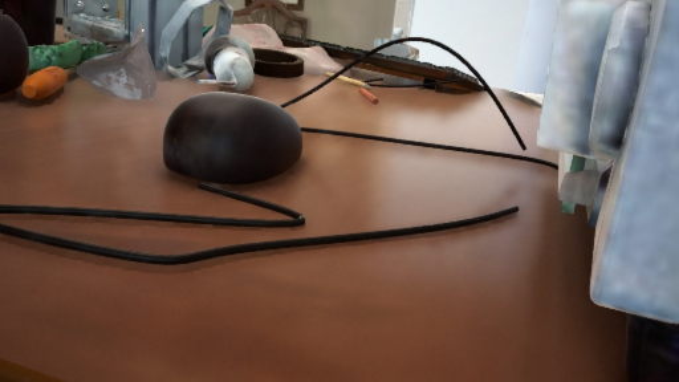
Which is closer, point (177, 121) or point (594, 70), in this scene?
point (594, 70)

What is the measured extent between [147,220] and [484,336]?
0.382ft

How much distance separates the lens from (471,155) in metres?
0.364

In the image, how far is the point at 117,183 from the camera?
22.4 centimetres

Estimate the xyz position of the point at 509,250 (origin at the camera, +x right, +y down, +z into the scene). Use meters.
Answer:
(0.062, 0.021, 0.202)

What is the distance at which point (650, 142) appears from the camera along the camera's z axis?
3.81 inches

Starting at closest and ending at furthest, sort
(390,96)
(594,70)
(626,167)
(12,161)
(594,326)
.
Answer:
1. (626,167)
2. (594,70)
3. (594,326)
4. (12,161)
5. (390,96)

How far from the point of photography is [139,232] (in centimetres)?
17.9

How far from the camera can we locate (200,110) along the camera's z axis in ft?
0.780

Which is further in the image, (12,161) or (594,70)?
(12,161)

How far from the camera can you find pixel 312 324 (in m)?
0.136

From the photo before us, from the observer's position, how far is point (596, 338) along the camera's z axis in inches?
5.71

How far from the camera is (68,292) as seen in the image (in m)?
0.137

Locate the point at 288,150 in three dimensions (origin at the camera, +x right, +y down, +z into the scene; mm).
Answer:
(-25, -19, 266)

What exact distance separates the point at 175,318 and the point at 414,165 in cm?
20.9

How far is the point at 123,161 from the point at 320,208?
0.331 ft

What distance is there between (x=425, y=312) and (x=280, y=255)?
5.0cm
